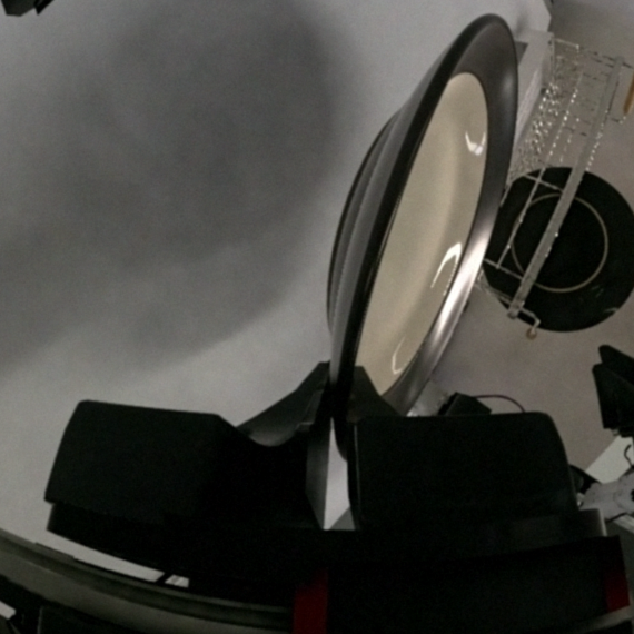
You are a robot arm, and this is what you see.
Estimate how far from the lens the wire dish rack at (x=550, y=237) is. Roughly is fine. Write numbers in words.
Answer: Forty centimetres
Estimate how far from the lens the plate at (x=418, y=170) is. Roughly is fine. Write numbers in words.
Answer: Sixteen centimetres
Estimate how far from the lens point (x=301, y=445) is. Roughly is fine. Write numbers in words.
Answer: Eight centimetres
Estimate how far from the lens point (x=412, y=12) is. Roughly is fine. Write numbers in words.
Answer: Twenty-four centimetres
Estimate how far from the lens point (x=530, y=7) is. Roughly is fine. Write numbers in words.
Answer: Thirty-nine centimetres
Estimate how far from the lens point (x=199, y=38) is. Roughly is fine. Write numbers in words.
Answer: Fifteen centimetres
